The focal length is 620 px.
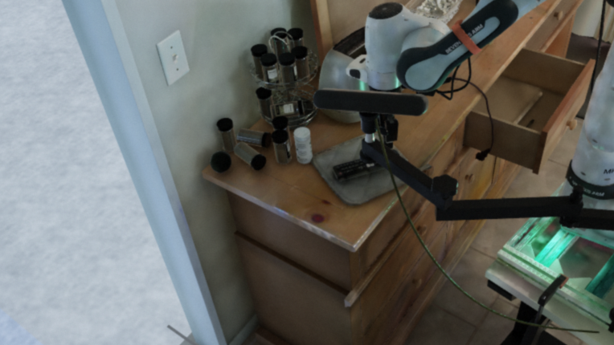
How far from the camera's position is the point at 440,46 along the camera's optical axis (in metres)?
1.180

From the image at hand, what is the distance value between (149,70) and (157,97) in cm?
7.6

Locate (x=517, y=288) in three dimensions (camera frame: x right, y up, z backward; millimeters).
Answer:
(490, -270, -1447)

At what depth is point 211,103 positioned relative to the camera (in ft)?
5.221

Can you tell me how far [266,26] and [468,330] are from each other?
1.288m

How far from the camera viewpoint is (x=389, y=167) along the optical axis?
0.958m

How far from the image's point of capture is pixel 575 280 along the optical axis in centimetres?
140.7

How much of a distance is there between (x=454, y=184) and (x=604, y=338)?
0.704 metres

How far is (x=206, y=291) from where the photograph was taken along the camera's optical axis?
190.3cm

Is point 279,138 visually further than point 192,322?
No

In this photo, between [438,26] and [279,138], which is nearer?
[438,26]

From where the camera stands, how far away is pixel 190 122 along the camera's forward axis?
1.553 metres

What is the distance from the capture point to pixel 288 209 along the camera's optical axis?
4.961 feet

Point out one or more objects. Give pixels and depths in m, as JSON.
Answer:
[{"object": "upright spice jar", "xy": [230, 142], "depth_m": 1.652}, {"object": "white canister", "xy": [304, 147], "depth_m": 1.575}, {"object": "spice rack", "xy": [308, 107], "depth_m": 1.760}]

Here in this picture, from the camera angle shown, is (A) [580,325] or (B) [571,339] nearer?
(A) [580,325]

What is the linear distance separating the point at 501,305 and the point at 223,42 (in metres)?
1.416

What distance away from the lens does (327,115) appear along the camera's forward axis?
1746 millimetres

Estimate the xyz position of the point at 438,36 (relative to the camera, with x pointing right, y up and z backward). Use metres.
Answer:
(0.264, 0.274, -1.252)
